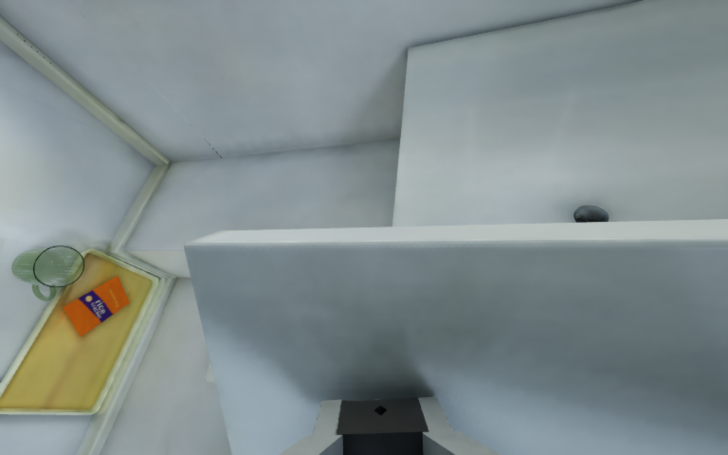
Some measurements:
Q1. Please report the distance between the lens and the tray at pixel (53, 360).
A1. Approximately 68 cm.

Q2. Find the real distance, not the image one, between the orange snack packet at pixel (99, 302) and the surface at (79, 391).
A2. Approximately 20 cm.

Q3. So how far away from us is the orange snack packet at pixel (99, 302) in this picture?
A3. Approximately 76 cm.

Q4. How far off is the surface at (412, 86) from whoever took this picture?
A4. Approximately 49 cm.

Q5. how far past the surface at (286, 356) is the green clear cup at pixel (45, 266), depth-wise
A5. Approximately 59 cm.

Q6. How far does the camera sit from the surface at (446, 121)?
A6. Approximately 43 cm.

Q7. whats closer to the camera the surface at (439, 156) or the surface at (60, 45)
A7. The surface at (439, 156).

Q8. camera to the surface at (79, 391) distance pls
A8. Approximately 73 cm.

